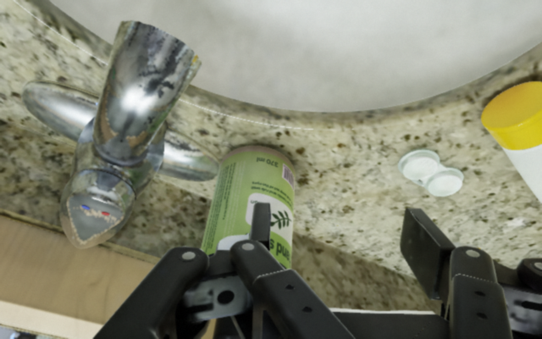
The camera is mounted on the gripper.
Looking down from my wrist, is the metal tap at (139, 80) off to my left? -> yep
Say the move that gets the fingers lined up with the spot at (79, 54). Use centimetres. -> left by 16.2 centimeters; up by 7.1 centimeters
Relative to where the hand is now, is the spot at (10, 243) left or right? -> left
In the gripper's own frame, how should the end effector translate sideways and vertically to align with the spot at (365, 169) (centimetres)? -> right by 5.0 centimeters; down by 2.4 centimeters
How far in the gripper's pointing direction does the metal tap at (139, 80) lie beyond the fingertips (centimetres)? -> 2.3 centimeters
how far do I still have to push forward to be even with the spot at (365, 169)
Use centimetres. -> 15.0 centimeters
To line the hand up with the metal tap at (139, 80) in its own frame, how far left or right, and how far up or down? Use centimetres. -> left by 9.2 centimeters; up by 6.1 centimeters
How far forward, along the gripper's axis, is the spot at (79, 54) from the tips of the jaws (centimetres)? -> 10.9 centimeters
